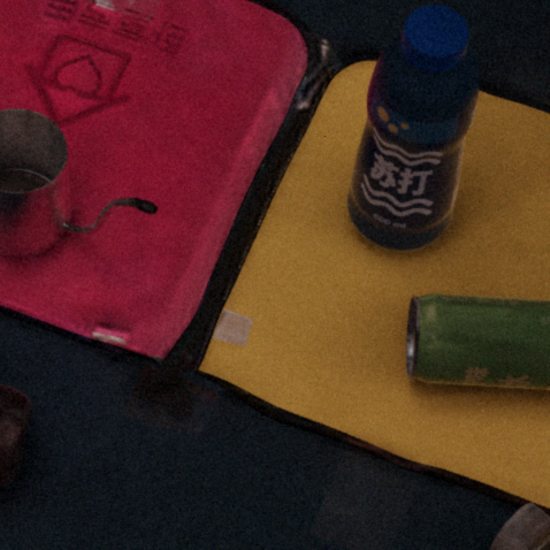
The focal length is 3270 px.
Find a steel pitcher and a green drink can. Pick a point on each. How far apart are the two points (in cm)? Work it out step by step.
Steel pitcher: pixel (23, 145), depth: about 215.2 cm
Green drink can: pixel (473, 329), depth: about 204.6 cm
Gap across the image: about 30.1 cm
Depth gap = 215.2 - 204.6 = 10.6 cm
Straight-line distance = sqrt(gap across the image^2 + depth gap^2) = sqrt(30.1^2 + 10.6^2) = 31.9 cm
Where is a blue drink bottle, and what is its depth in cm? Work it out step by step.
Location: (407, 115)
Edges: (362, 133), (462, 154)
Span in the image = sqrt((462 - 362)^2 + (154 - 133)^2) = 102 px
Actual span: about 6.4 cm
Distance from the camera = focal length * actual span / span in the image = 3270 * 6.4 / 102 = 205.2 cm
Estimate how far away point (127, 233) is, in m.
2.150
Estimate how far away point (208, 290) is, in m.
2.126
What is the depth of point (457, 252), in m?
2.143
